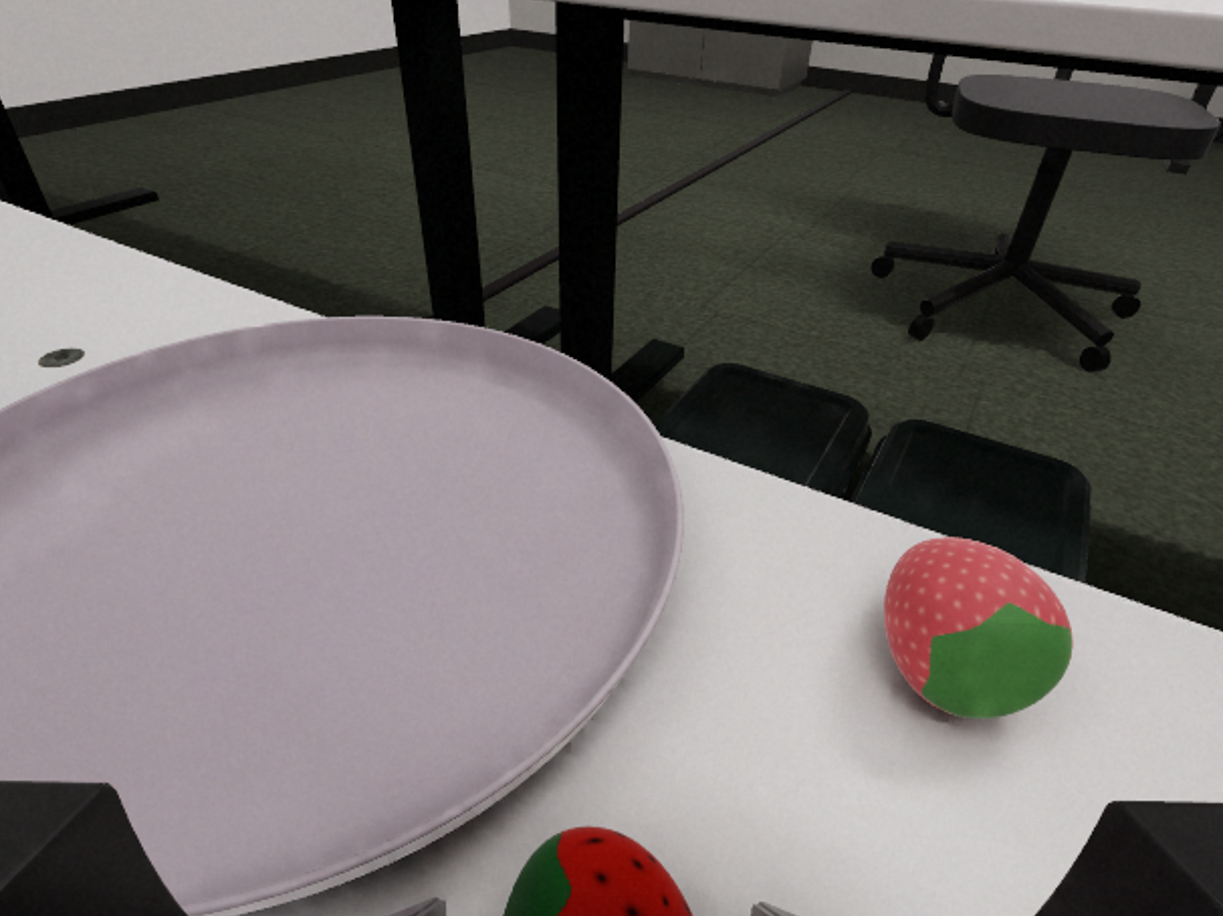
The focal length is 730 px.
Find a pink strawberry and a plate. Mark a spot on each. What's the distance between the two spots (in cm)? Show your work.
Pink strawberry: pixel (999, 662), depth ≈ 18.8 cm
Plate: pixel (336, 628), depth ≈ 22.6 cm
Difference in the image plane ≈ 18.6 cm
Depth difference = 22.6 − 18.8 = 3.8 cm
Total distance = √(difference in the image plane² + depth difference²) = √(18.6² + 3.8²) = 19.0 cm
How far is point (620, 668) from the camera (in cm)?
19.4
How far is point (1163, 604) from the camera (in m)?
1.06
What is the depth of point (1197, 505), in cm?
124.0
